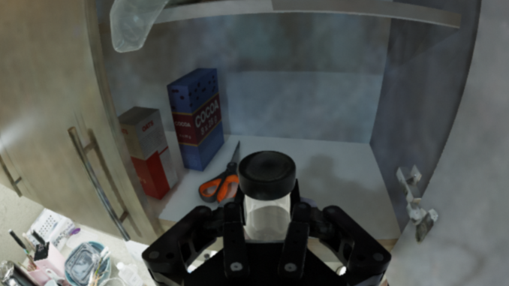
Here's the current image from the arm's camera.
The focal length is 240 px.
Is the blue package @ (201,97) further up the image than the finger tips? yes
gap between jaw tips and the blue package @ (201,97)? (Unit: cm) 27 centimeters
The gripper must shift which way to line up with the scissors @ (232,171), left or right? left
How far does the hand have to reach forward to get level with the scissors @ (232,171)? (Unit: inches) 8 inches
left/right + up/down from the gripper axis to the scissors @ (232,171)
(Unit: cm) left by 7 centimeters and down by 9 centimeters
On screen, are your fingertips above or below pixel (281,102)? below
